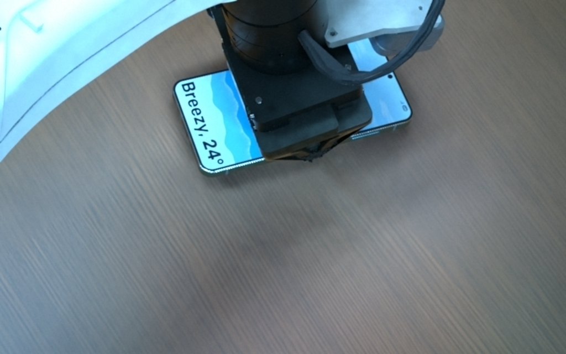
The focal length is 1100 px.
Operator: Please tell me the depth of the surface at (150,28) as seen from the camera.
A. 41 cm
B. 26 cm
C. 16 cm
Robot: A. 41 cm
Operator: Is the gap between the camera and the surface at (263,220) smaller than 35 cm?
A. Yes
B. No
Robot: B. No
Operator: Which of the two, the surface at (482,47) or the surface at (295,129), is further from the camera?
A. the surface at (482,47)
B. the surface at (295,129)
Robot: A. the surface at (482,47)
